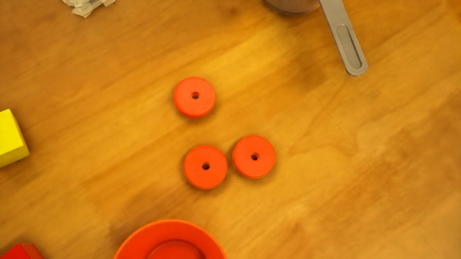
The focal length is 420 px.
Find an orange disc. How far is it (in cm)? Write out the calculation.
Pixel: (217, 156)
Edge pixels: (183, 167), (227, 167)
Apparent size = 227 - 183 = 44 px
Physical size ≈ 3.7 cm
Depth = focal length * physical size / apparent size = 420 * 3.7 / 44 = 35.3 cm
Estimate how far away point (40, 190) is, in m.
0.353
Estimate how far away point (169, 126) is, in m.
0.377
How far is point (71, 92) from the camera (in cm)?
37.8
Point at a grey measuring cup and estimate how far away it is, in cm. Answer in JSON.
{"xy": [337, 12], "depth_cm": 35.7}
